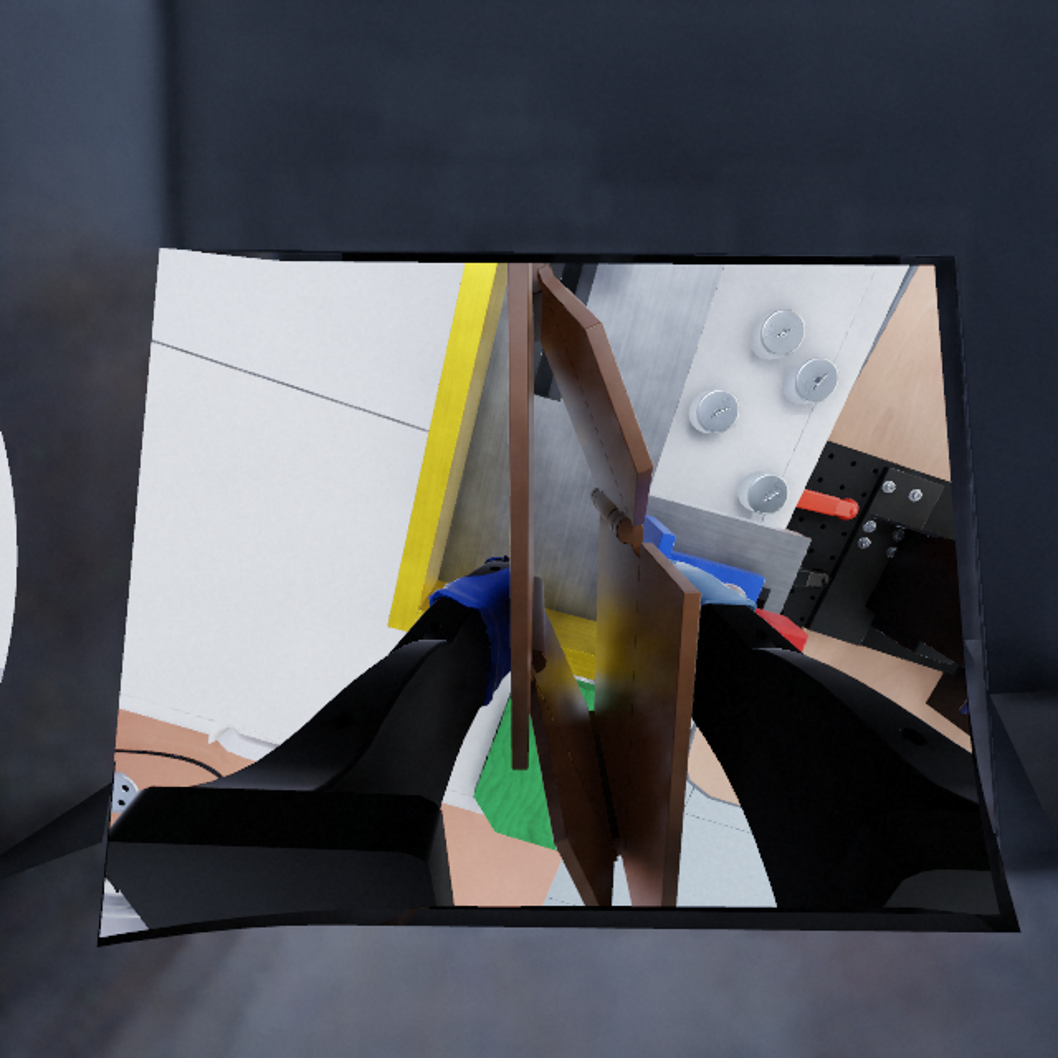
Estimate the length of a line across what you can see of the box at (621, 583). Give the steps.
Physical size ≈ 3.1 cm
Edges: (510, 585), (692, 583)
Apparent size = √((692 - 510)² + (585 - 583)²) = 182 px
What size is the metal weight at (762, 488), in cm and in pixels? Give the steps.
Physical size ≈ 2.5 cm
Edges: (762, 471), (762, 514)
Apparent size = 514 - 471 = 43 px
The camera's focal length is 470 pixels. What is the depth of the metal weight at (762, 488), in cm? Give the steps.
Depth = focal length · physical size / apparent size = 470 · 2.5 / 43 = 27.3 cm
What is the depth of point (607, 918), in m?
0.02
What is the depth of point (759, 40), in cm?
2.0
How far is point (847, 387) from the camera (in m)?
0.28
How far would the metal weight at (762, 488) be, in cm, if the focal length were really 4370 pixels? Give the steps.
Depth = focal length · physical size / apparent size = 4370 · 2.5 / 43 = 254.1 cm
